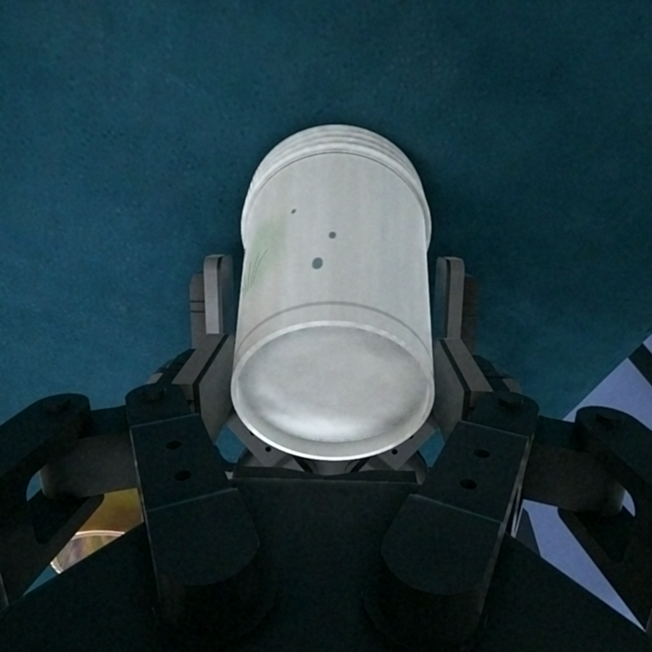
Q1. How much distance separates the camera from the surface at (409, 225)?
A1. 6.4 in

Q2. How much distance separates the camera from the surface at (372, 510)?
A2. 3.1 in

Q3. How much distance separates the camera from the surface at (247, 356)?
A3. 5.0 in

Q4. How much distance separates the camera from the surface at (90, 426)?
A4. 4.3 in

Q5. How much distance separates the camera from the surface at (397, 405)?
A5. 5.7 in

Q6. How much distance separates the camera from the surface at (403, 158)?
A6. 7.5 in

